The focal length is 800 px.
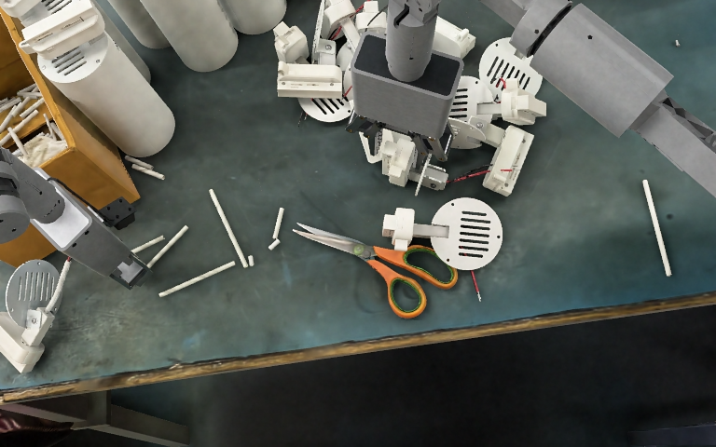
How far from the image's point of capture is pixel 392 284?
92.4 cm

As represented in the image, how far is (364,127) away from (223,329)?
29.9 cm

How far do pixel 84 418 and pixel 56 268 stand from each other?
0.395m

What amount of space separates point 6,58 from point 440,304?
0.645 metres

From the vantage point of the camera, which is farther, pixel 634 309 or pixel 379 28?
pixel 379 28

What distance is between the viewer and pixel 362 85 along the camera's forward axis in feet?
2.422

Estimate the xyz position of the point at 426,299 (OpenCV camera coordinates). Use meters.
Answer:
(0.079, 0.088, 0.921)

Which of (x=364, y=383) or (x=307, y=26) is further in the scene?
(x=364, y=383)

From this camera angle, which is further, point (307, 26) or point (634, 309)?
point (307, 26)

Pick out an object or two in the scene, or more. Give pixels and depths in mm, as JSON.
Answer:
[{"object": "white fixture", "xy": [288, 74], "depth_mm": 976}, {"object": "orange handled scissors", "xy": [391, 276], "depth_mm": 925}]

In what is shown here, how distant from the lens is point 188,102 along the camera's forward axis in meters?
1.071

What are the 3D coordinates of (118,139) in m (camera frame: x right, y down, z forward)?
(-0.301, -0.106, 1.005)

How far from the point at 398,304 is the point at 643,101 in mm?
443

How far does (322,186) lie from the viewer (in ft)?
3.261

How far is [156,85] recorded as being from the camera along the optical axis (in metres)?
1.090

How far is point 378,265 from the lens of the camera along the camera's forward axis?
933 millimetres

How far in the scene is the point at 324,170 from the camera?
100.1cm

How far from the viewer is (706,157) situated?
546 mm
